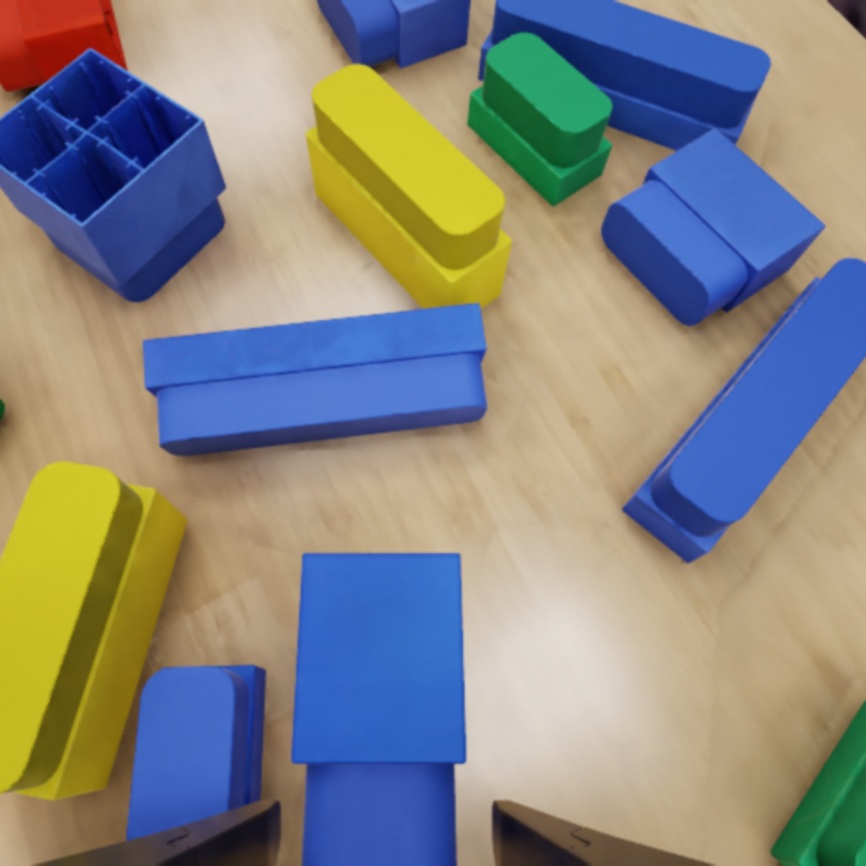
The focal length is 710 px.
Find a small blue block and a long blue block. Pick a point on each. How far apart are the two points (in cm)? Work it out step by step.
Small blue block: at (684, 233), depth: about 28.6 cm
Long blue block: at (245, 400), depth: about 26.1 cm
Offset across the image: about 18.3 cm
Depth offset = 28.6 - 26.1 = 2.5 cm
Distance = sqrt(offset across the image^2 + depth offset^2) = sqrt(18.3^2 + 2.5^2) = 18.5 cm
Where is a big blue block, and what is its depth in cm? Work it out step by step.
Location: (406, 743)
Opposite edges: (293, 709), (464, 709)
Apparent span = 464 - 293 = 171 px
Physical span: about 3.1 cm
Depth = focal length * physical span / apparent span = 710 * 3.1 / 171 = 12.9 cm
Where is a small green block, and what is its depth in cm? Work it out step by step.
Location: (543, 134)
Opposite edges: (485, 61), (602, 173)
Apparent span = sqrt((602 - 485)^2 + (173 - 61)^2) = 162 px
Physical span: about 7.2 cm
Depth = focal length * physical span / apparent span = 710 * 7.2 / 162 = 31.6 cm
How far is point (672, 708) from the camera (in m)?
0.25
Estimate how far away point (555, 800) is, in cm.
23.7
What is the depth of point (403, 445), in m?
0.28
